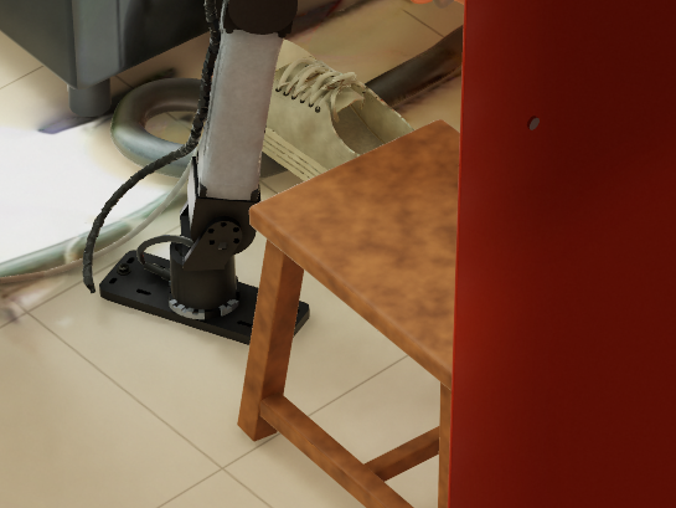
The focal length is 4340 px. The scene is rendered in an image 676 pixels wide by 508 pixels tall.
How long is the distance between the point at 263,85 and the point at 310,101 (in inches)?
9.82

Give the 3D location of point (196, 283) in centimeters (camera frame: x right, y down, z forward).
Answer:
(-13.4, 2.8, 410.6)

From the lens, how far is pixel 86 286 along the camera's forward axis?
414.3 cm

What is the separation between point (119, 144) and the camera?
14.212 feet

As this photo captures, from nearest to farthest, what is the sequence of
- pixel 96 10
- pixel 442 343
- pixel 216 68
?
pixel 442 343
pixel 216 68
pixel 96 10

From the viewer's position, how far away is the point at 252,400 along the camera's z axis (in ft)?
13.055

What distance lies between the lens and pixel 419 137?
3935mm

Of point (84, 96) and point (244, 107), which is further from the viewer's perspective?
point (84, 96)

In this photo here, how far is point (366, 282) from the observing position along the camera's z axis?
3.771 m

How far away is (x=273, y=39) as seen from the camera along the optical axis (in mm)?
3939

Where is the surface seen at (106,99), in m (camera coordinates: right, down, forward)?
(-0.235, -0.156, 4.407)

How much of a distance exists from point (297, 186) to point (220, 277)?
25.4cm

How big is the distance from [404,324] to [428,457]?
9.36 inches

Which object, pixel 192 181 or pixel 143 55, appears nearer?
pixel 192 181

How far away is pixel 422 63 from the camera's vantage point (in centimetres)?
441.3

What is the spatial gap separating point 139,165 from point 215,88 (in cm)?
34.6

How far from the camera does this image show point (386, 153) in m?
3.917

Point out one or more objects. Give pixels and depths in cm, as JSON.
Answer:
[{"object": "small wooden stool", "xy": [370, 231], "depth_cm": 382.7}]
